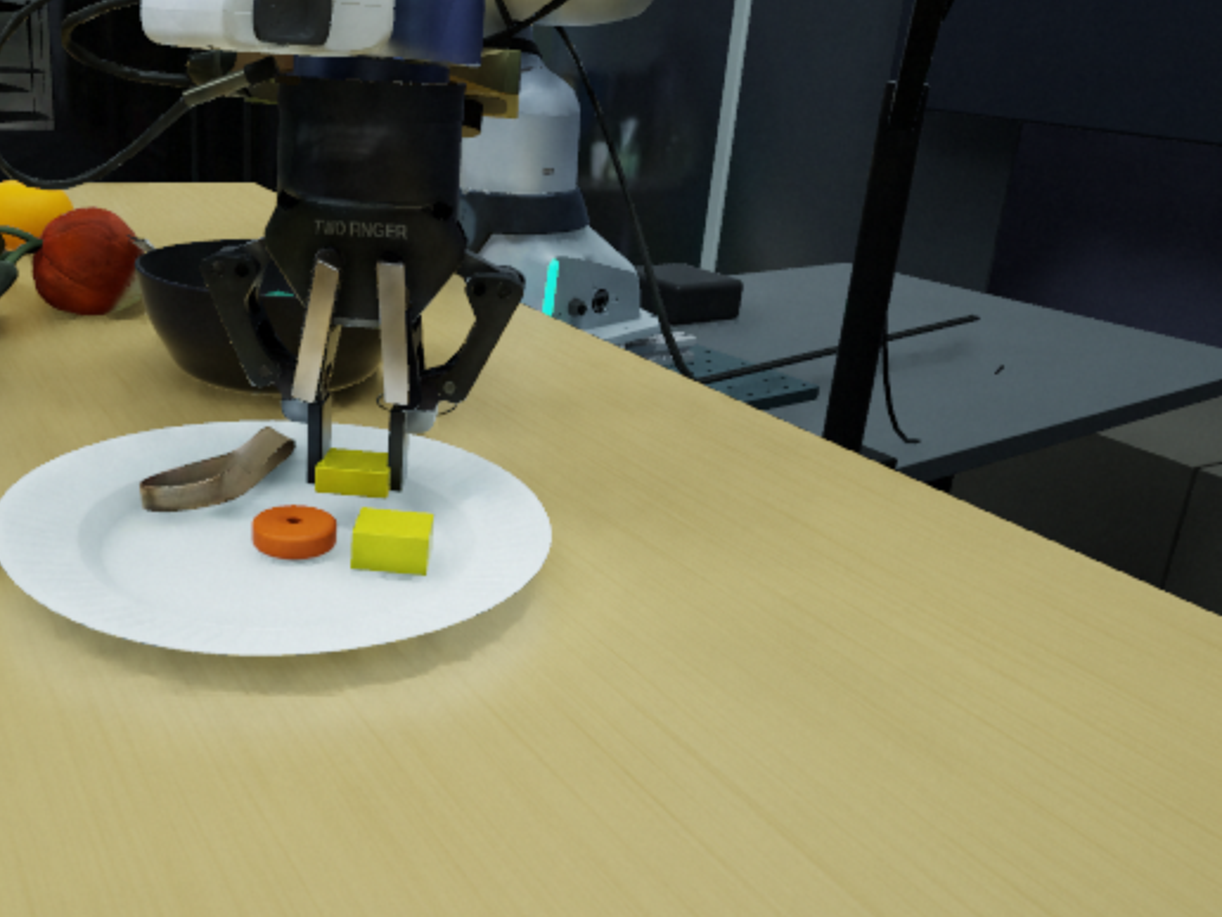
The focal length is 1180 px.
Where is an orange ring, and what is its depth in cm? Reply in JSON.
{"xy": [268, 531], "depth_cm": 48.7}
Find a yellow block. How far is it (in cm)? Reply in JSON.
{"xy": [351, 470], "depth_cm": 51.0}
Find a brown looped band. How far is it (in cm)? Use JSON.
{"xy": [219, 472], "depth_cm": 54.5}
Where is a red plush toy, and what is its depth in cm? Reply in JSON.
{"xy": [105, 247], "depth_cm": 82.2}
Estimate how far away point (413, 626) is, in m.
0.415
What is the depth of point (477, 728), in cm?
38.7
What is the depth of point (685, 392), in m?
0.766
